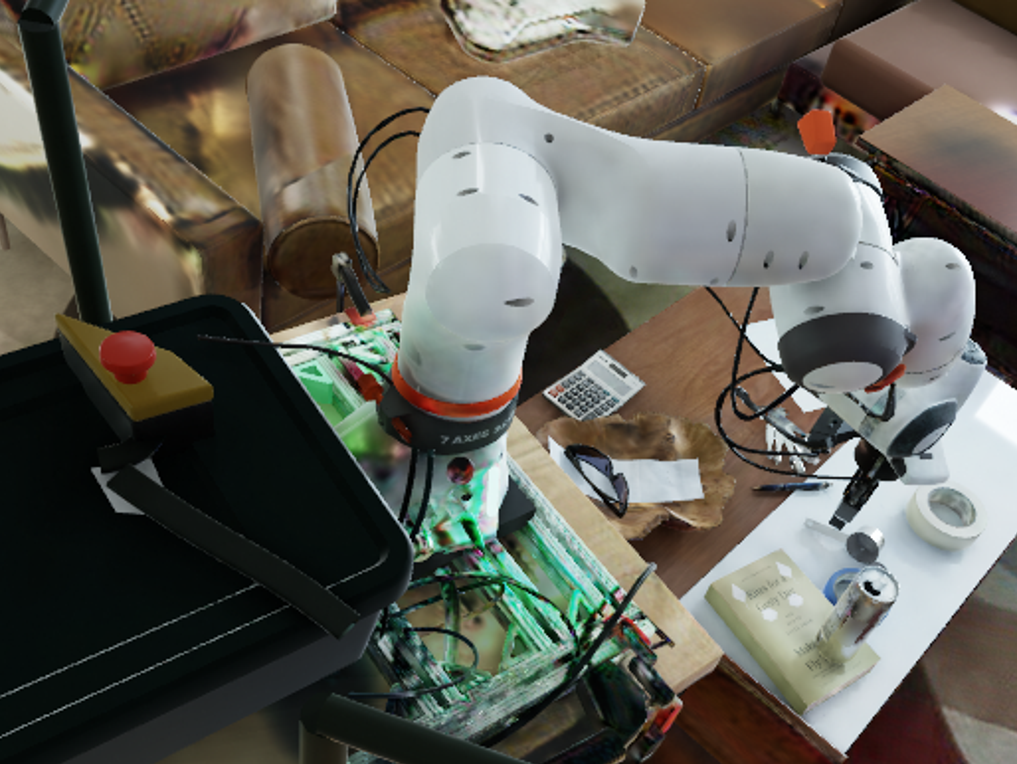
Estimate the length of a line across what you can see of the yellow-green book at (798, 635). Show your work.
Physical size ≈ 21.4 cm
Edges: (742, 566), (842, 689)
Size in pixels = √((842 − 742)² + (689 − 566)²) = 159 px
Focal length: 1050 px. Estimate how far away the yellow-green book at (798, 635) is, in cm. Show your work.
Distance from the camera = focal length × physical size ÷ size in pixels = 1050 × 21.4 ÷ 159 = 141.3 cm
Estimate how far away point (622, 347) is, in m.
1.78
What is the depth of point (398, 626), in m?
0.96
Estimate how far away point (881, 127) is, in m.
2.12
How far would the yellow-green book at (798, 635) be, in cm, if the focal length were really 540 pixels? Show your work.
Distance from the camera = focal length × physical size ÷ size in pixels = 540 × 21.4 ÷ 159 = 72.7 cm
